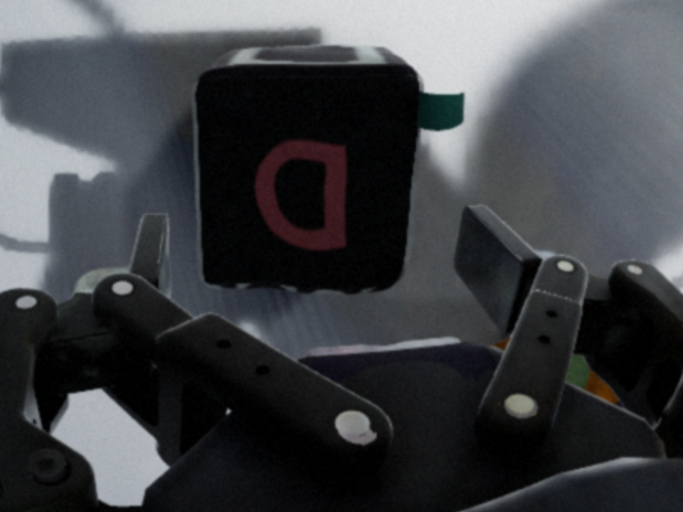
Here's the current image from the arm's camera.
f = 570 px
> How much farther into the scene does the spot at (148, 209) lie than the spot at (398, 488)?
Around 203 mm.
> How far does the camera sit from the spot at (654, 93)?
Around 260 mm.
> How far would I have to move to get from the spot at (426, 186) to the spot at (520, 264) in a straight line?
Around 144 mm.
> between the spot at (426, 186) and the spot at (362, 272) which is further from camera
The spot at (426, 186).
